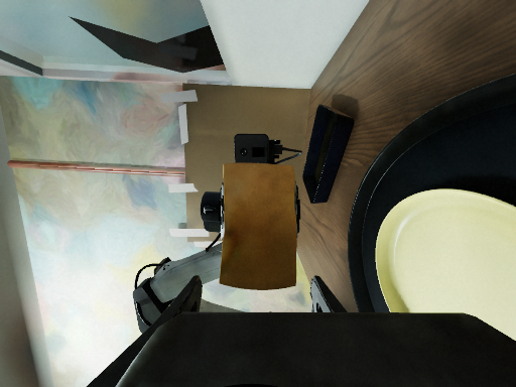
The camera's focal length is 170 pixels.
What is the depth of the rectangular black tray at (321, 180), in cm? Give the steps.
Actual size ≈ 27.6 cm
Edge pixels: (308, 197), (337, 110)
Apparent size = √((337 − 308)² + (197 − 110)²) = 92 px
Distance = focal length × actual size ÷ apparent size = 170 × 27.6 ÷ 92 = 51.0 cm
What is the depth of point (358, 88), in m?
0.39
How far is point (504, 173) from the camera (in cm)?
14.5
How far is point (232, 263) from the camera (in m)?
0.12
